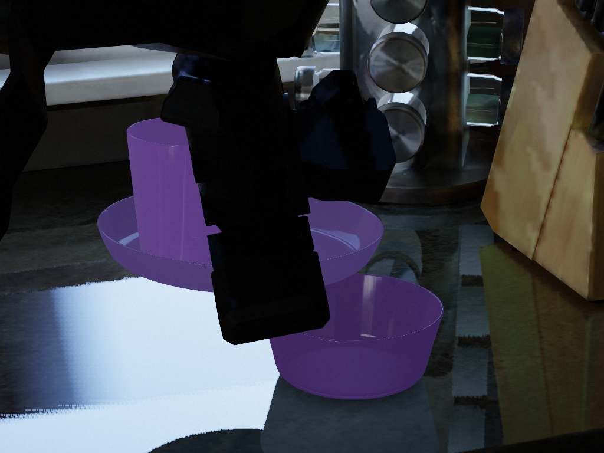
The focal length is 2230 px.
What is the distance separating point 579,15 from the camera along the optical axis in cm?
156.9

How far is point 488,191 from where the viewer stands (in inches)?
67.85

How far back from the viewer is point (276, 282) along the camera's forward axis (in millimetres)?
1241

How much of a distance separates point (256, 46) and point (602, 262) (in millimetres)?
463

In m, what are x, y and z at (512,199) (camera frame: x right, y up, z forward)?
(0.159, 0.021, 1.685)

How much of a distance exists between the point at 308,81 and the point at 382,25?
3.70 inches

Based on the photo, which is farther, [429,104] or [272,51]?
[429,104]

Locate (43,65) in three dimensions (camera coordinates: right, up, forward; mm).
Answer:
(-115, 72, 994)

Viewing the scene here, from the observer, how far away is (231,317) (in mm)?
1236

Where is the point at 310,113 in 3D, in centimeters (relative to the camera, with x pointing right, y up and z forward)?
(0.5, 6.4, 127.5)

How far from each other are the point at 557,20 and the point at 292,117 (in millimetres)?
373

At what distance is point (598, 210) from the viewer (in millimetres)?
1566

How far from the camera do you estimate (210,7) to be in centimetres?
112.2

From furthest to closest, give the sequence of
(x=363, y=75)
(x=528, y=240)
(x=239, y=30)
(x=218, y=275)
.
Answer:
(x=363, y=75)
(x=528, y=240)
(x=218, y=275)
(x=239, y=30)

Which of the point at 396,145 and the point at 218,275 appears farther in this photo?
the point at 396,145

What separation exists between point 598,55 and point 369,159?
333 mm

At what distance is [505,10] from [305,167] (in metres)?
0.599

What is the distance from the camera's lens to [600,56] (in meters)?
1.542

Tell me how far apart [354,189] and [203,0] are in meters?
0.195

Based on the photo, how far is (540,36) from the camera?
161.0 centimetres

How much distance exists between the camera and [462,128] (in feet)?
5.944

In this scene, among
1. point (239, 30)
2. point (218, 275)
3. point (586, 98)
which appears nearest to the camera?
point (239, 30)

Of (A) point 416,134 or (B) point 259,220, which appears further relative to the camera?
(A) point 416,134
